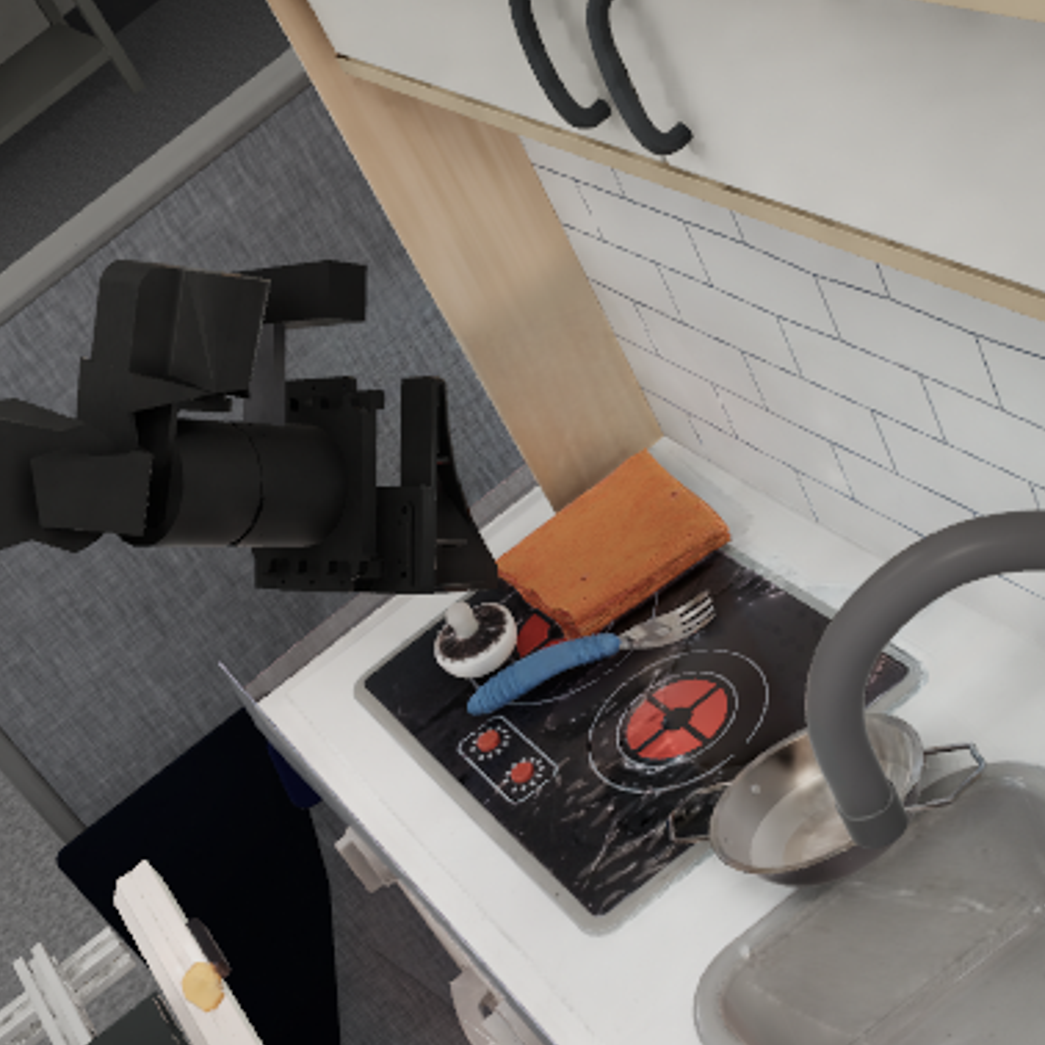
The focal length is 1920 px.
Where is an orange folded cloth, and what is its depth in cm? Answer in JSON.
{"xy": [653, 518], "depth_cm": 102.4}
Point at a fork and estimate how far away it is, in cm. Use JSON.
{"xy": [581, 648], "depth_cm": 97.4}
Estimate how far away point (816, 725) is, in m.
0.683
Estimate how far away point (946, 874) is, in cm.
81.7
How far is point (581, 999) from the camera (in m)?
0.842
